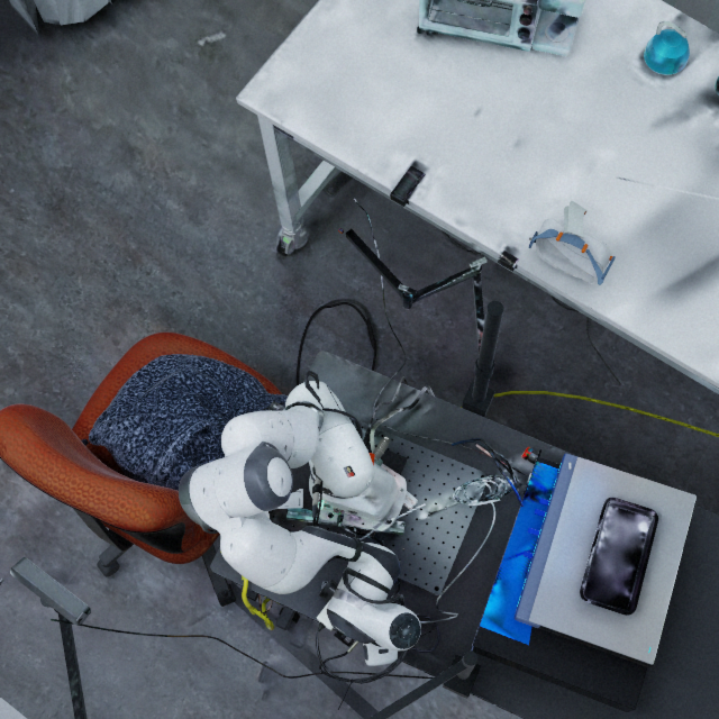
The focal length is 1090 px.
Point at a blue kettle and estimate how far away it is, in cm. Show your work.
Location: (666, 45)
Edge pixels: (657, 72), (679, 28)
Apparent span = sqrt((679 - 657)^2 + (72 - 28)^2) = 49 px
True span ≈ 13.2 cm
Depth = focal length * true span / apparent span = 1090 * 13.2 / 49 = 293.6 cm
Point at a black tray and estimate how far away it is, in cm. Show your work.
Location: (619, 539)
Edge pixels: (605, 608), (633, 503)
Apparent span = sqrt((633 - 605)^2 + (608 - 503)^2) = 109 px
True span ≈ 23.5 cm
Depth = focal length * true span / apparent span = 1090 * 23.5 / 109 = 235.0 cm
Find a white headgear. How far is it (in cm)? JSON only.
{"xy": [575, 257], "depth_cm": 259.5}
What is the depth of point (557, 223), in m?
2.62
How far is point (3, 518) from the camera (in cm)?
330.1
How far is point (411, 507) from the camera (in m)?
2.48
